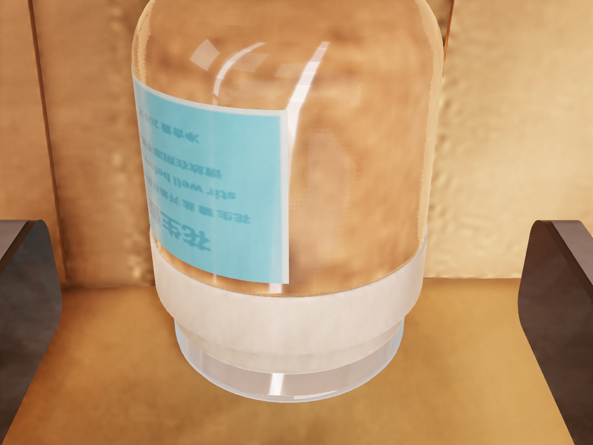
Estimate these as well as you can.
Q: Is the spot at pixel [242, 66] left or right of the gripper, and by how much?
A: 0.9 centimetres left
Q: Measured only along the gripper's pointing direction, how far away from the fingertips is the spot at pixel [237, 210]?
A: 1.4 centimetres
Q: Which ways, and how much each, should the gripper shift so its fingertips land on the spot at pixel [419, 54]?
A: 2.6 centimetres right, 2.9 centimetres up, 2.7 centimetres forward
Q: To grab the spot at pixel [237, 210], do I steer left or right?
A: left
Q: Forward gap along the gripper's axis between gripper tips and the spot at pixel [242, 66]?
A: 1.5 centimetres
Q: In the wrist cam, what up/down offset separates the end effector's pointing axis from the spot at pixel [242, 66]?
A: 3.0 centimetres up
